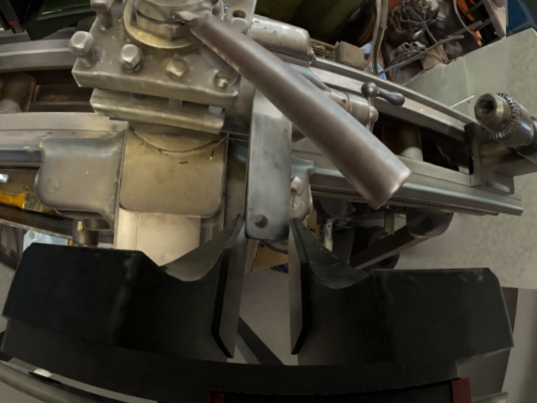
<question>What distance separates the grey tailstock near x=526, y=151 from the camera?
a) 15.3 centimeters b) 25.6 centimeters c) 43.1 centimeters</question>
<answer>b) 25.6 centimeters</answer>
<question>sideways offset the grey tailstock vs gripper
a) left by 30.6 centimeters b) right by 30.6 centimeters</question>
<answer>b) right by 30.6 centimeters</answer>
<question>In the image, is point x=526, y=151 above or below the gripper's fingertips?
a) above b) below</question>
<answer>a) above</answer>
